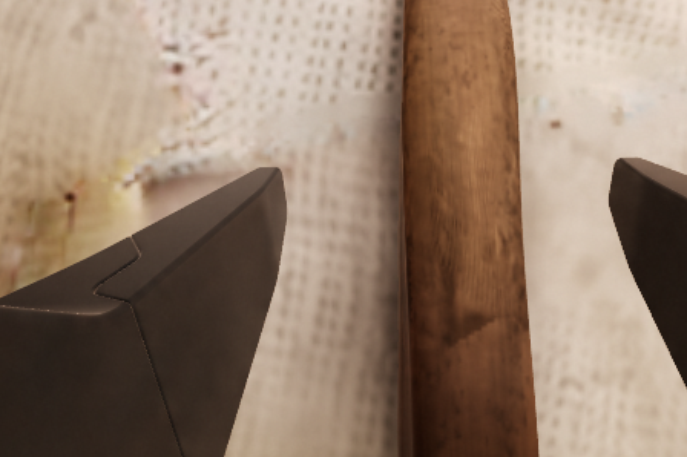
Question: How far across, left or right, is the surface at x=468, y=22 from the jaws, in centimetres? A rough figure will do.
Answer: Something like 1 cm right.

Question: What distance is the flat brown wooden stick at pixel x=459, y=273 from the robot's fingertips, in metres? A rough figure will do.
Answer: Distance is 0.05 m.

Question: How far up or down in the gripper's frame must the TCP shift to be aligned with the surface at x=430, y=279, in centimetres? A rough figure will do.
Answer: Shift 4 cm down.

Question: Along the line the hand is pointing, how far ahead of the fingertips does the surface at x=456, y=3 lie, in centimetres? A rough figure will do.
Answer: Close to 8 cm.

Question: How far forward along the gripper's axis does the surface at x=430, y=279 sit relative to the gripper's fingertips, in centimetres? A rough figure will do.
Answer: The surface at x=430, y=279 is 2 cm ahead.

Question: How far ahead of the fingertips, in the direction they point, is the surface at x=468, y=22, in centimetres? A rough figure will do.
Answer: Something like 7 cm.

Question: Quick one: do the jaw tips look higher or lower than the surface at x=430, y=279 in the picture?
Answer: In the picture, the jaw tips appear higher than the surface at x=430, y=279.

